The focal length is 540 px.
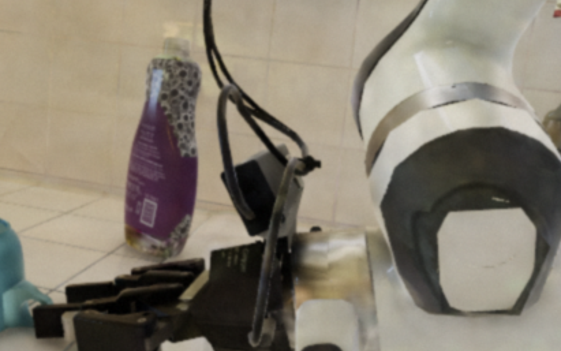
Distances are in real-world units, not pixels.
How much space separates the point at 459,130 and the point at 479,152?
0.044 feet

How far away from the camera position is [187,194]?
1.798ft

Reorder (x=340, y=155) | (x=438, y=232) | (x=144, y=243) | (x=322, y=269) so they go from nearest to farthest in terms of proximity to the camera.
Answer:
1. (x=438, y=232)
2. (x=322, y=269)
3. (x=144, y=243)
4. (x=340, y=155)

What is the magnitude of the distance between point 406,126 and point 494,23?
0.105 m

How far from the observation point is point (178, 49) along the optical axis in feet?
1.791

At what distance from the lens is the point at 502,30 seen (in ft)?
1.096

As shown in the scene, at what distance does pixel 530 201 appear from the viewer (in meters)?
0.251

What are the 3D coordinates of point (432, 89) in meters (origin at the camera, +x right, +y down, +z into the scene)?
(0.079, -0.046, 0.290)

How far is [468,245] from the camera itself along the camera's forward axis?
263 mm

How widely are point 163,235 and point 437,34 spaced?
34.3 cm

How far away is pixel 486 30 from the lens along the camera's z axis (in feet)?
1.095

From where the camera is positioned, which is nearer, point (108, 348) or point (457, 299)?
point (457, 299)

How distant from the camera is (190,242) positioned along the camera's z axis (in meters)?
0.633

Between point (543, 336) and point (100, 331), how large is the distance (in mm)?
249

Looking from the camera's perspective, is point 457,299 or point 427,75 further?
point 427,75

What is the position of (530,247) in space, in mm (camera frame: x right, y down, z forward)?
(113, 33, 261)

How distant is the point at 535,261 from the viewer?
0.264 metres
